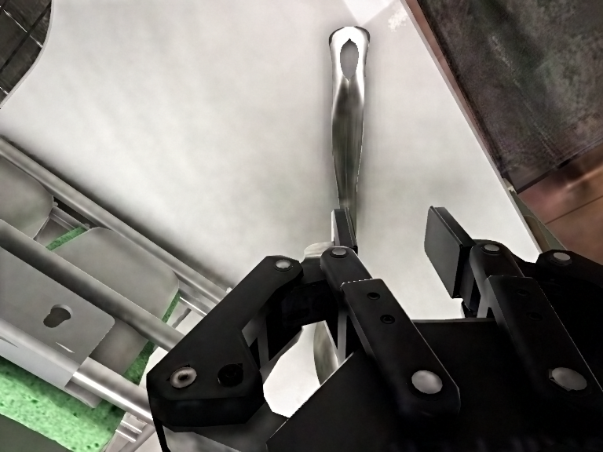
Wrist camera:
Prompt: How far is the metal utensil at (349, 122) from the spot at (202, 334) (cm)? Format: JSON
Response: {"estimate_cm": 13.5}

Prompt: Measure the sink bottom grid at (33, 26) to the spot at (184, 279), straight line. Answer in cm. Format: JSON
Response: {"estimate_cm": 32.5}

Prompt: When you look at this photo, can you tell me which of the two, the metal utensil at (349, 122) or the sink bottom grid at (33, 26), is positioned farther away from the camera that took it? Format: JSON
Response: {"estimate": "sink bottom grid"}

Prompt: I want the one farther from the camera, the spot at (113, 359) or the spot at (530, 76). Format: JSON
Response: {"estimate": "spot at (530, 76)"}

